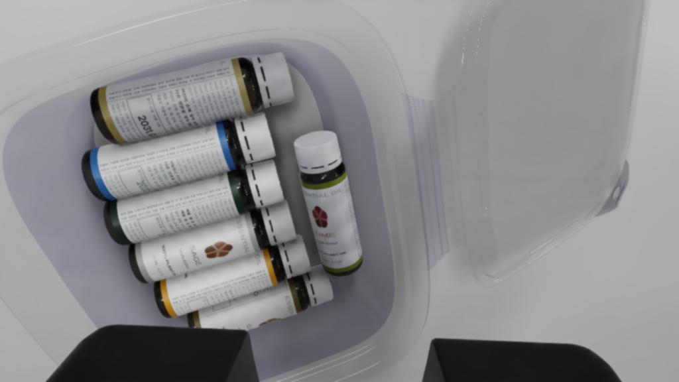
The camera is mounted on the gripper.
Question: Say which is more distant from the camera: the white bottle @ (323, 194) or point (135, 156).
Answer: The white bottle @ (323, 194), I'd say.

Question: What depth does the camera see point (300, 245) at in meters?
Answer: Looks like 0.213 metres.

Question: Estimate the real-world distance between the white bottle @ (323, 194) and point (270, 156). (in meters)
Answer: It's about 0.032 metres.

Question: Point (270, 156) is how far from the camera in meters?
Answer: Close to 0.184 metres.

